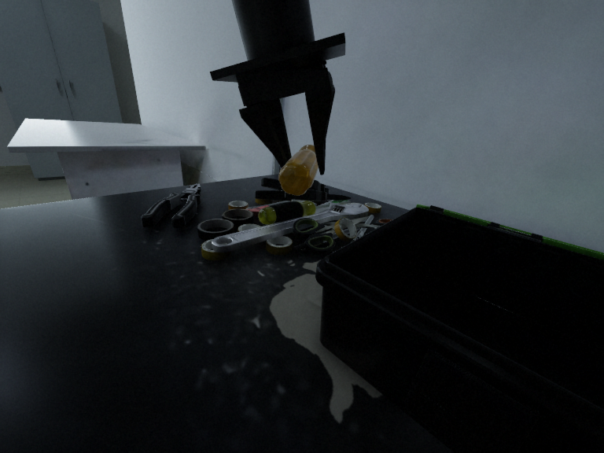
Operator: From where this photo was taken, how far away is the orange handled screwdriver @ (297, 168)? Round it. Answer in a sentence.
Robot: It's 7 inches away.
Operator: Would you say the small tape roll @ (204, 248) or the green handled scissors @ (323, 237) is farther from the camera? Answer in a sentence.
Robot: It would be the green handled scissors.
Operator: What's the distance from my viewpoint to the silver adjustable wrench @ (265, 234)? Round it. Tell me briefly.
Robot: Somewhere near 12 inches.
